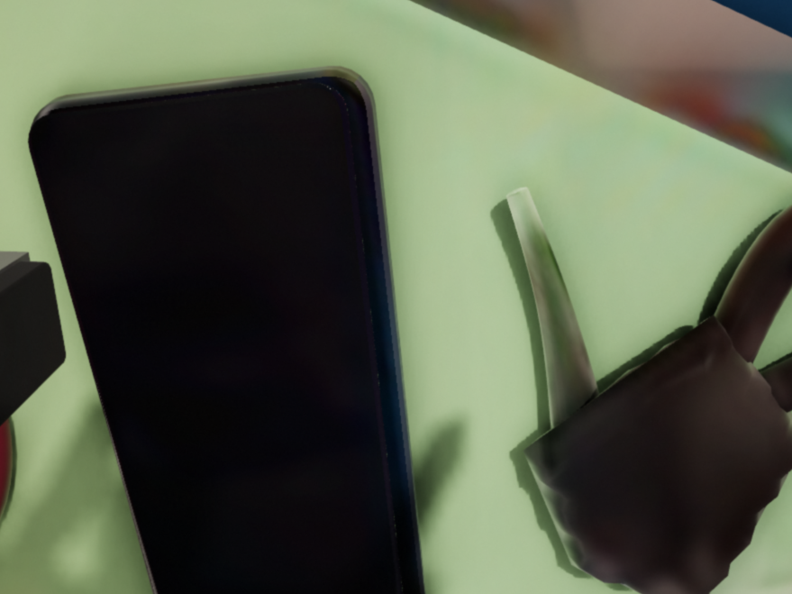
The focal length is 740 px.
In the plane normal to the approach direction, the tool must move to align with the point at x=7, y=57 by 0.093 metres left and 0.021 metres up.
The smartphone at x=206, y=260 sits 0.100 metres from the gripper's fingertips.
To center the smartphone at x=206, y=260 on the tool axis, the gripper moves 0.049 metres left and 0.022 metres down.
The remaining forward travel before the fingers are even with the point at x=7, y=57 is 0.092 metres.
